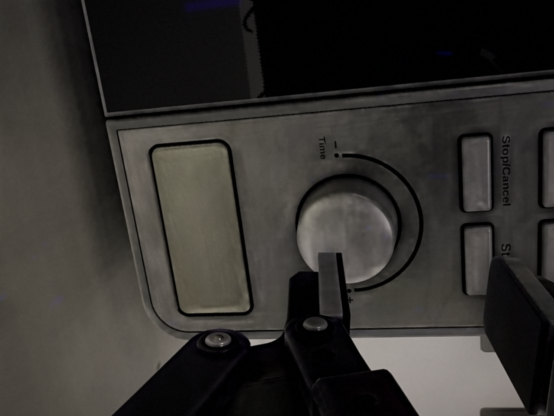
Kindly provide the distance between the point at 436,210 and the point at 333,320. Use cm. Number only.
7.7
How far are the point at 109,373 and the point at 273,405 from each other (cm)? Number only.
12.3
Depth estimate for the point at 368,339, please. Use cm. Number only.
55.9
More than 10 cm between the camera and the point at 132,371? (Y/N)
Y
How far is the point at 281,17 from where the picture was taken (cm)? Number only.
17.6
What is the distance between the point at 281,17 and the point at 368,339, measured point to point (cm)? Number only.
42.8
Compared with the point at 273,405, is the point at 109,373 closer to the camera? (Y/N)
N
